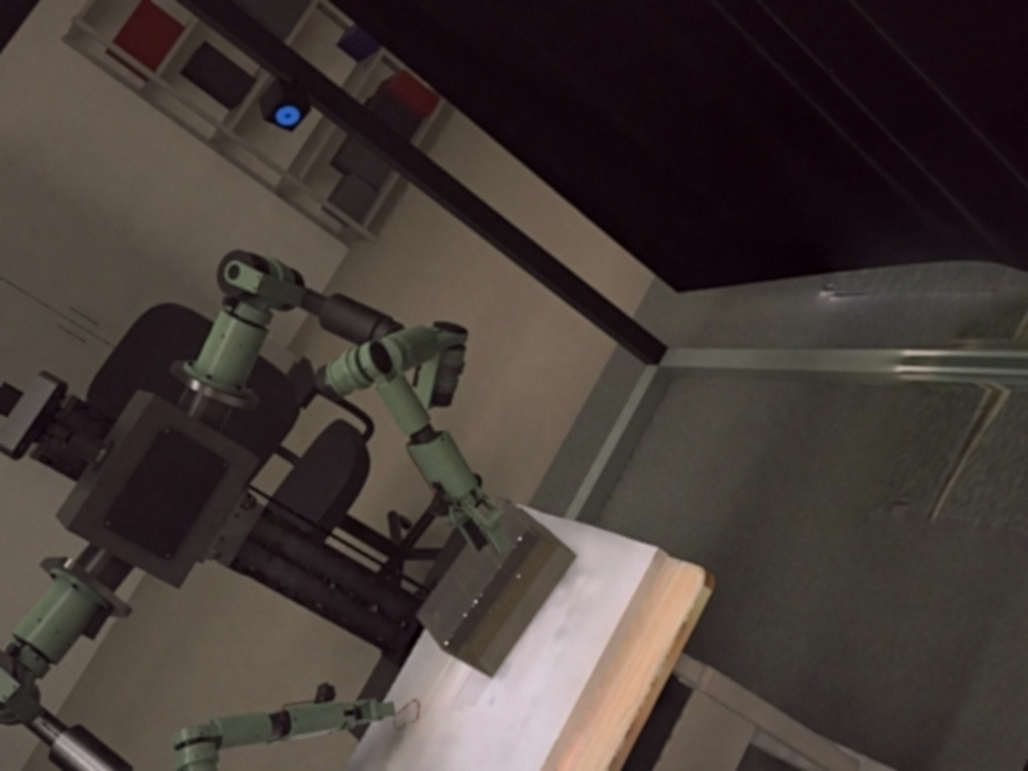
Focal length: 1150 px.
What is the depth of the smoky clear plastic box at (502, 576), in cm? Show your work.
True size ≈ 23.7 cm
Endpoints: (448, 654), (540, 523)
Size in the image = √((540 − 448)² + (654 − 523)²) = 160 px
Depth = focal length × true size / size in the image = 1150 × 23.7 / 160 = 170.3 cm
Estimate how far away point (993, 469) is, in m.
2.075
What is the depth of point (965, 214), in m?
2.093
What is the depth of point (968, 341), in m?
2.301
